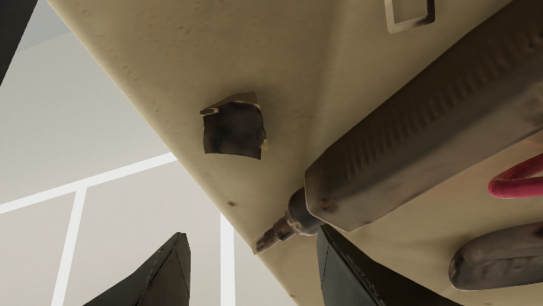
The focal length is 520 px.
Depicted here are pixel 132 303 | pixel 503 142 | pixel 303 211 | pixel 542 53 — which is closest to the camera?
pixel 132 303

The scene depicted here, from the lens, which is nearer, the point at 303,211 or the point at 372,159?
the point at 372,159

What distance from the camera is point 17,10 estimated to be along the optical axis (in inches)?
19.60

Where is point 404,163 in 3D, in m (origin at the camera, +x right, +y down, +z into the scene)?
(0.041, 0.003, 0.160)

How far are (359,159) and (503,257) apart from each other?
0.357 ft

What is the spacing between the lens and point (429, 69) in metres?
0.16

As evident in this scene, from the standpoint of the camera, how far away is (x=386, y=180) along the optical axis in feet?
0.55

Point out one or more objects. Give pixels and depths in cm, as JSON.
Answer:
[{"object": "small black plastic fragment", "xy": [234, 130], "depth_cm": 17.5}, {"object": "dark grey plastic cover", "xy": [537, 251], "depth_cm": 23.0}, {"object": "red cable", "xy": [512, 182], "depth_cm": 16.3}]

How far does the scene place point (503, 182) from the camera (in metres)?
0.17

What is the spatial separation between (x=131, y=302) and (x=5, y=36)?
1.495 feet

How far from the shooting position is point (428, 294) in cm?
9.1

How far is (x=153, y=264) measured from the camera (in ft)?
0.38

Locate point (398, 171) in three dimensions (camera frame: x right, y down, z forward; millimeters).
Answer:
(40, 6, 163)

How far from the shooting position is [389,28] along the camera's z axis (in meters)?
0.15

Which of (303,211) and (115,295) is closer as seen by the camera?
(115,295)

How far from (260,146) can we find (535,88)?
0.08 meters

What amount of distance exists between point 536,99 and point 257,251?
0.12 metres

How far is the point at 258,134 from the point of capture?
173 mm
